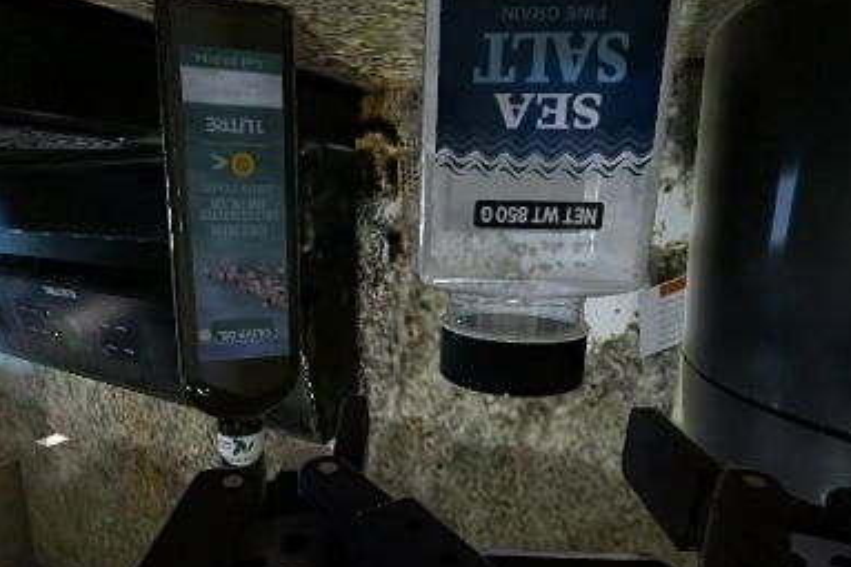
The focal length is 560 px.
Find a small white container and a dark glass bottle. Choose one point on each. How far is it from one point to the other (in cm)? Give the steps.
Small white container: at (518, 58), depth ≈ 16.1 cm
Dark glass bottle: at (216, 130), depth ≈ 30.2 cm
Difference across the image ≈ 13.2 cm
Depth difference = 30.2 - 16.1 = 14.1 cm
Distance = √(difference across the image² + depth difference²) = √(13.2² + 14.1²) = 19.3 cm
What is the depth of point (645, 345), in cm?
41.5
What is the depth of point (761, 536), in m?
0.092
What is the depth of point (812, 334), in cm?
18.0
